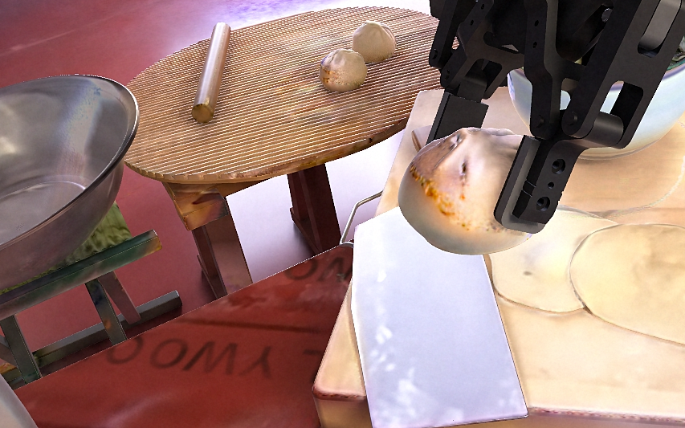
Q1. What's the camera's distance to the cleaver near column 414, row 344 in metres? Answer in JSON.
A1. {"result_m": 0.496}

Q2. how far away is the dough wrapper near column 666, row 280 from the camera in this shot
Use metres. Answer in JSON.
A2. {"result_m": 0.503}

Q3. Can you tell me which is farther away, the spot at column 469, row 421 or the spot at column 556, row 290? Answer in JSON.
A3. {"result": "spot at column 556, row 290"}

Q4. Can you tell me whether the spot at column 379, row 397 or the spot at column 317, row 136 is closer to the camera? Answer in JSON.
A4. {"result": "spot at column 379, row 397"}

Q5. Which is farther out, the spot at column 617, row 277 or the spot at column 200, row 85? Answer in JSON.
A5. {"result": "spot at column 200, row 85"}

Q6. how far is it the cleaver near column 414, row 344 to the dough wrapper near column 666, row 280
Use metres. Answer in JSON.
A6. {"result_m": 0.164}

